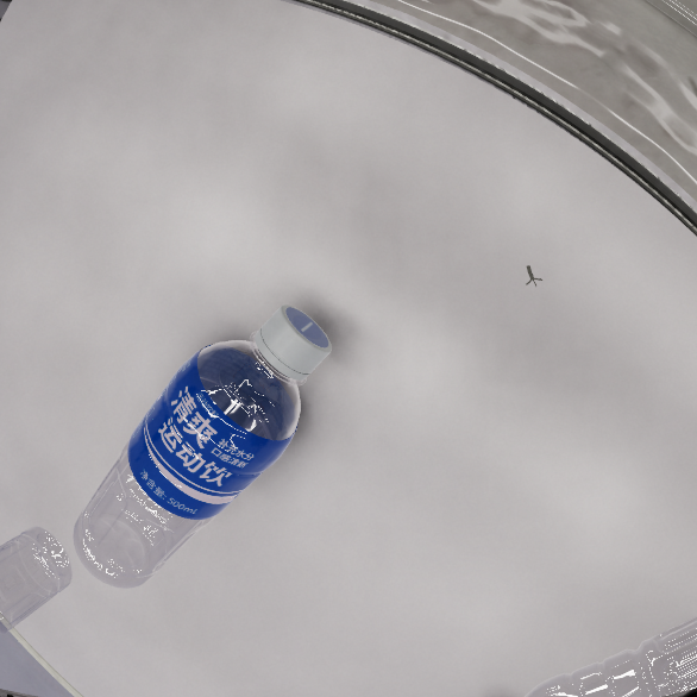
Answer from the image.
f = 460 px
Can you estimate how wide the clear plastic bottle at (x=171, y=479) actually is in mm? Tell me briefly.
About 62 millimeters.
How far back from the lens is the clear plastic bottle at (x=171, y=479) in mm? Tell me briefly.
Somewhere near 205 millimeters.
